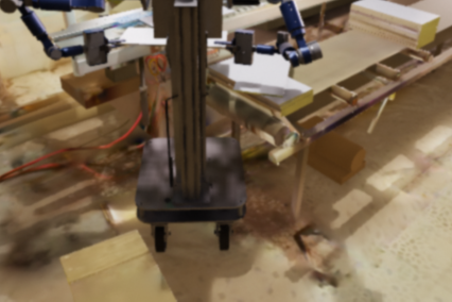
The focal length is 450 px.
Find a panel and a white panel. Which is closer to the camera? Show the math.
Panel: at (376, 3), depth: about 301.9 cm
White panel: at (136, 39), depth: about 211.3 cm
Compare the depths: 211.3 < 301.9
Answer: white panel
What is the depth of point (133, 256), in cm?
190.4
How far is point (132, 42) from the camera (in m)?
2.08
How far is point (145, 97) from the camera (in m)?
2.44
